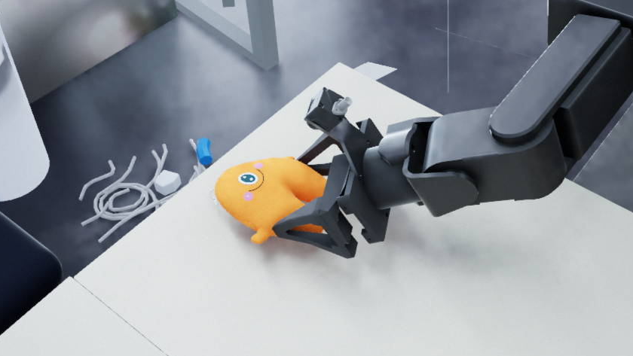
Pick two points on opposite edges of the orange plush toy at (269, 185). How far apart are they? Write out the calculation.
True size ≈ 8.4 cm
Endpoints: (233, 217), (299, 161)
Size in the image = √((299 − 233)² + (217 − 161)²) = 87 px
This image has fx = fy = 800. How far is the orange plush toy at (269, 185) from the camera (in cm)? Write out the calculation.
Depth = focal length × true size / size in the image = 800 × 8.4 / 87 = 77.2 cm
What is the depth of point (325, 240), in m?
0.728
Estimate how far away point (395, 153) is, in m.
0.678
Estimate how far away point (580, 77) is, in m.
0.643
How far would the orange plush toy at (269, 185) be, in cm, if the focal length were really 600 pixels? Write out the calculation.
Depth = focal length × true size / size in the image = 600 × 8.4 / 87 = 57.9 cm
